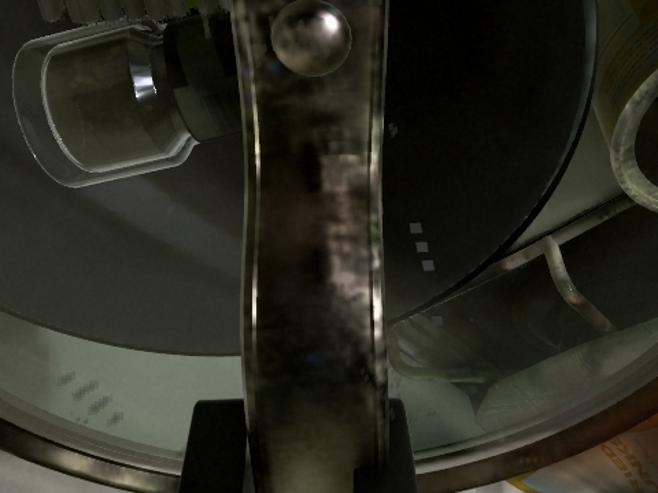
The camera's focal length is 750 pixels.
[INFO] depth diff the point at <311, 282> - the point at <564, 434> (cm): -8.7
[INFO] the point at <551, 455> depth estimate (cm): 16.9
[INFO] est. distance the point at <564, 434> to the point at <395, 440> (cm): 9.0
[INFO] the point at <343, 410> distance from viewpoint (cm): 8.3
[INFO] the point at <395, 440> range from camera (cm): 9.2
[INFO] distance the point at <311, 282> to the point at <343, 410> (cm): 1.5
